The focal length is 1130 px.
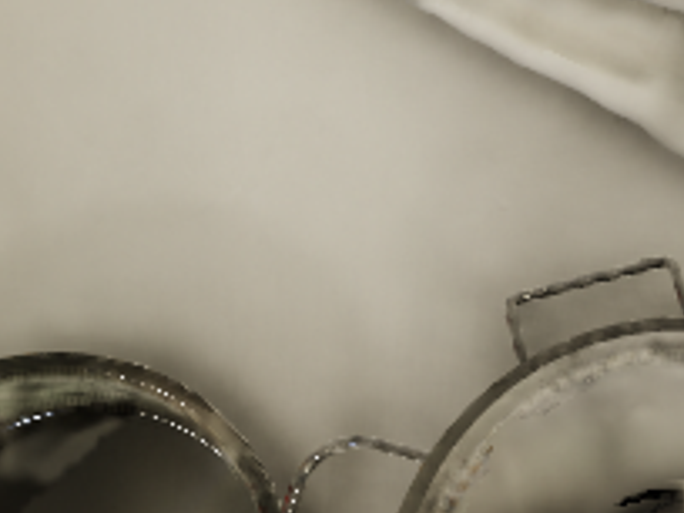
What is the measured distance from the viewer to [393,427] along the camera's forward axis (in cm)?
23.9

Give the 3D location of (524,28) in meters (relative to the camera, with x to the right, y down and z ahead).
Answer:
(0.040, -0.051, 0.248)

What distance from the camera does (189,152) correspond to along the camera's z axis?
10.61 inches

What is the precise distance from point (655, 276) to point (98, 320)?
12.0 cm

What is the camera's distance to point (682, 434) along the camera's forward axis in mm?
175

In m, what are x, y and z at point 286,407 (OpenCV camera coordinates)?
(-0.010, 0.032, 0.246)

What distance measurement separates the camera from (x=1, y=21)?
291mm

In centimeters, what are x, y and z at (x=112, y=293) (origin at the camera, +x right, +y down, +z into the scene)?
(-4.7, 0.8, 26.2)

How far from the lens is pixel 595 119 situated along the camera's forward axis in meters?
0.25

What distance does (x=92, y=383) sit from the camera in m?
0.24

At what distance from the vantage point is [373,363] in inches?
9.62

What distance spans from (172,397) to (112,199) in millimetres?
62

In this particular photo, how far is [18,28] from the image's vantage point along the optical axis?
11.38 inches

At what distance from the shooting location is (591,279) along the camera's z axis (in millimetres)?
204
